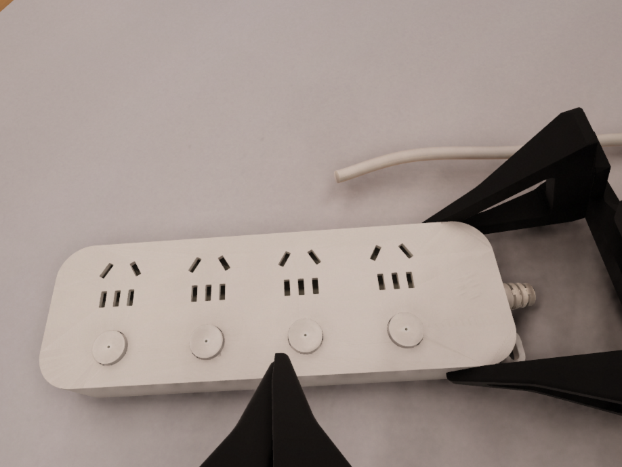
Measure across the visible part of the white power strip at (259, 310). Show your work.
Actual span ≈ 22.1 cm
Edges: (46, 324), (535, 294)
Apparent span = √((535 - 46)² + (324 - 294)²) = 490 px
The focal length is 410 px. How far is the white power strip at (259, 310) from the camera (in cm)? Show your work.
Depth = focal length × actual span / apparent span = 410 × 22.1 / 490 = 18.5 cm
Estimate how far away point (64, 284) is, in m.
0.191
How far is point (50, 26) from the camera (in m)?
0.326
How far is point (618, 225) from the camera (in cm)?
15.6
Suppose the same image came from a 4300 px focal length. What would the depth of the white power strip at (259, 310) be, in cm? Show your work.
Depth = focal length × actual span / apparent span = 4300 × 22.1 / 490 = 193.9 cm
